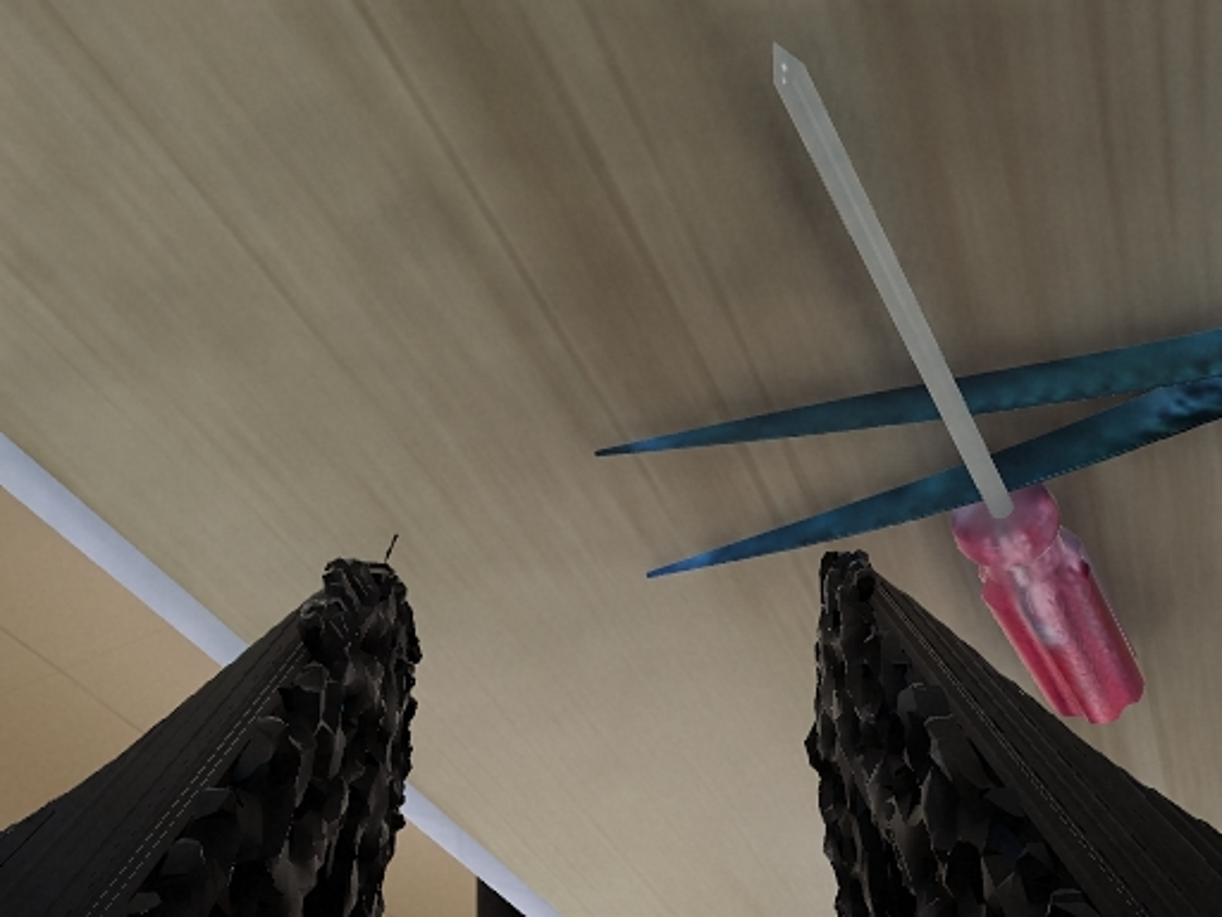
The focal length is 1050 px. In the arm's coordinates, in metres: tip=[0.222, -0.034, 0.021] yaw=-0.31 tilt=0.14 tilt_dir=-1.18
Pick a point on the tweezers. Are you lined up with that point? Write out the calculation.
Tweezers: pixel (1177, 407)
Spot straight below the gripper: (575, 331)
Error right in the image ≈ 0.076 m
Error up in the image ≈ -0.012 m
Image right, in the arm's axes = (cos(yaw), sin(yaw)) = (cos(-0.31), sin(-0.31)) = (0.952, -0.305)
Image up, in the arm's axes = (-sin(yaw), cos(yaw)) = (0.305, 0.952)
Move = error right × image right + error up × image up = 0.076 × (0.952, -0.305) + (-0.012) × (0.305, 0.952) = (0.069, -0.035) m
Target = tip + move = (0.222, -0.034) + (0.069, -0.035) = (0.291, -0.069) m
Length of the move = √(0.069² + (-0.035)²) = 0.077 m
Lined up (within 0.02 m)? 0.077 ≥ 0.02, so no
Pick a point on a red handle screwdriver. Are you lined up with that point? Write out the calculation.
Red handle screwdriver: pixel (1089, 674)
Spot straight below the gripper: (575, 331)
Error right in the image ≈ 0.073 m
Error up in the image ≈ -0.054 m
Image right, in the arm's axes = (cos(yaw), sin(yaw)) = (cos(-0.31), sin(-0.31)) = (0.952, -0.305)
Image up, in the arm's axes = (-sin(yaw), cos(yaw)) = (0.305, 0.952)
Move = error right × image right + error up × image up = 0.073 × (0.952, -0.305) + (-0.054) × (0.305, 0.952) = (0.053, -0.074) m
Target = tip + move = (0.222, -0.034) + (0.053, -0.074) = (0.275, -0.108) m
Length of the move = √(0.053² + (-0.074)²) = 0.091 m
Lined up (within 0.02 m)? 0.091 ≥ 0.02, so no
